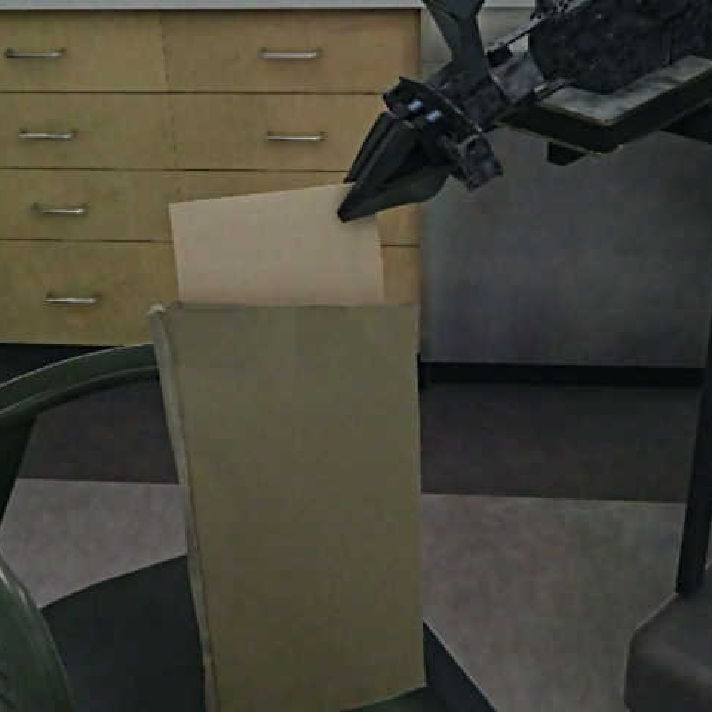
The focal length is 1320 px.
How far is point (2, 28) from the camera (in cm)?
238.8
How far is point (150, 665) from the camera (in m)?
1.281
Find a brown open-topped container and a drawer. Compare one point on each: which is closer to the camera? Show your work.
Brown open-topped container: pixel (258, 408), depth ≈ 101.1 cm
Drawer: pixel (298, 137), depth ≈ 240.1 cm
Compare the depths: 101.1 < 240.1
Closer to the camera: brown open-topped container
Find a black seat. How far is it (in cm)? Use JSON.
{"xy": [125, 665], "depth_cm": 128.0}
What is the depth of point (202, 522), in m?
1.041
